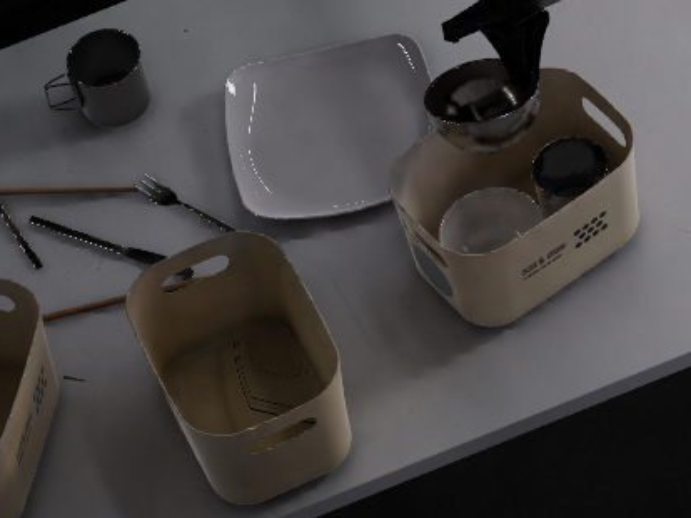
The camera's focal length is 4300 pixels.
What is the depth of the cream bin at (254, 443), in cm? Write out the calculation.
Actual size ≈ 27.9 cm
Edges: (189, 247), (306, 482)
Apparent size = sqrt((306 - 189)^2 + (482 - 247)^2) = 263 px
Distance from the camera = focal length * actual size / apparent size = 4300 * 27.9 / 263 = 456.2 cm
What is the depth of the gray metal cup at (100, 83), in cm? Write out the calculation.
Actual size ≈ 10.3 cm
Edges: (89, 118), (118, 30)
Apparent size = sqrt((118 - 89)^2 + (118 - 30)^2) = 93 px
Distance from the camera = focal length * actual size / apparent size = 4300 * 10.3 / 93 = 476.2 cm
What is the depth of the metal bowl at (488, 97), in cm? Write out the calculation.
Actual size ≈ 12.0 cm
Edges: (426, 106), (539, 106)
Apparent size = 539 - 426 = 113 px
Distance from the camera = focal length * actual size / apparent size = 4300 * 12.0 / 113 = 456.6 cm
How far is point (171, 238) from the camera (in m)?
4.689
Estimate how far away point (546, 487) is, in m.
5.345
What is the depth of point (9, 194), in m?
4.742
